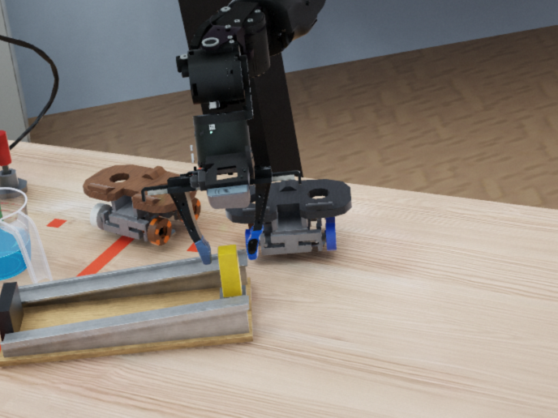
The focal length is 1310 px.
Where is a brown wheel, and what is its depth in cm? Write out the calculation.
Position in the image: (160, 228)
Opposite edges: (159, 217), (159, 245)
Size in the image = 245 - 217 = 28 px
Real size ~ 3.4 cm
Depth = focal length * real size / size in the image = 1310 * 3.4 / 28 = 159.1 cm
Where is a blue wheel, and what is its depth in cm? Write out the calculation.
Position in the image: (328, 237)
Opposite edges: (327, 222), (329, 250)
Size in the image = sqrt((329 - 327)**2 + (250 - 222)**2) = 28 px
Real size ~ 3.2 cm
Depth = focal length * real size / size in the image = 1310 * 3.2 / 28 = 149.7 cm
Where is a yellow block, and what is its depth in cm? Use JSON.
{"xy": [231, 253], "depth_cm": 137.4}
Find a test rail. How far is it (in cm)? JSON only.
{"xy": [79, 326], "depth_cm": 137.5}
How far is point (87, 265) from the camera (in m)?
1.55
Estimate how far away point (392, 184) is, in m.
3.30
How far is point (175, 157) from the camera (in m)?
3.58
